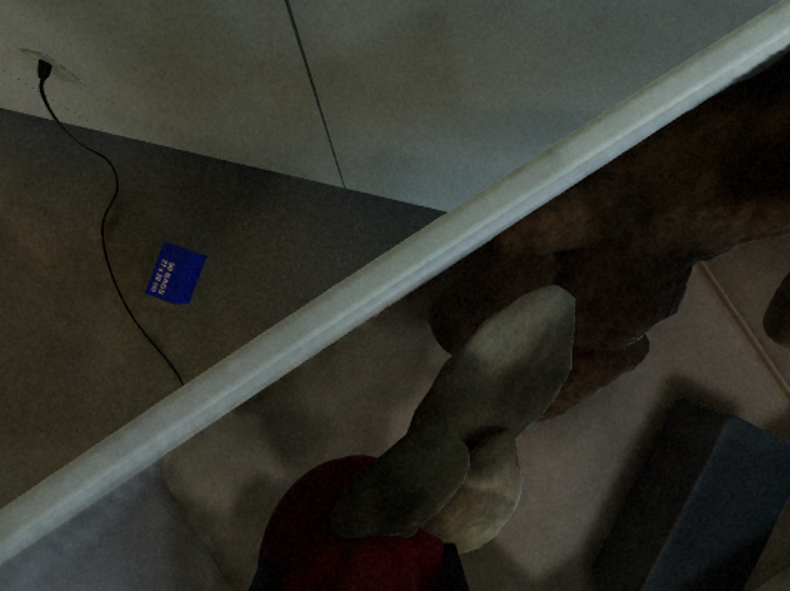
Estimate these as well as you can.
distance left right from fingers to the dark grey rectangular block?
Right: 18 cm
